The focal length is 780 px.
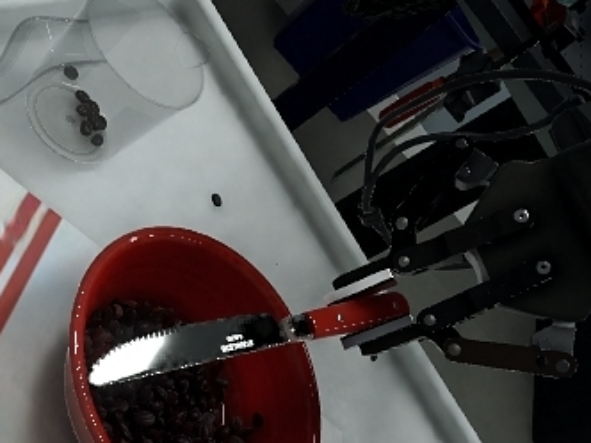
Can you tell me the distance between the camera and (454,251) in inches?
15.16

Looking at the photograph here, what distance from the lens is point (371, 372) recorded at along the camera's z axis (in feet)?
1.98

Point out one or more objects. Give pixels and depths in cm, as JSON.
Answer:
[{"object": "clear container", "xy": [68, 88], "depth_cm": 42.0}, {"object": "knife", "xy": [168, 346], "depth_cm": 30.3}]

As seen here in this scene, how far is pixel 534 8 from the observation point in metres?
0.71

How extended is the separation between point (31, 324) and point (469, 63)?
512 mm

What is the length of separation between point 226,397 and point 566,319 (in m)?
0.20

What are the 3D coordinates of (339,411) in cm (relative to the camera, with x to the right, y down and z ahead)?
(3.1, 13.6, 55.1)

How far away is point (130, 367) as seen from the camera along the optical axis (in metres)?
0.28

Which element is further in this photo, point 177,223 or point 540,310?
point 177,223

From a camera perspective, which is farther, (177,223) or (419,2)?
(419,2)

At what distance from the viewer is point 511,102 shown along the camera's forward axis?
0.83 meters

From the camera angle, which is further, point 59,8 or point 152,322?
point 59,8

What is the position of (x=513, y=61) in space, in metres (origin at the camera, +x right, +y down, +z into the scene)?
(0.186, -0.137, 0.702)

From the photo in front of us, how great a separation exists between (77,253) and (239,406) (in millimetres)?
131

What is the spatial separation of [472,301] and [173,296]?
0.555ft

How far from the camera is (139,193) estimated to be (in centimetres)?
49.9

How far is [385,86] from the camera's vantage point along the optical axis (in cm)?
227.3

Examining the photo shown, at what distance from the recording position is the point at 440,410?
2.059 ft
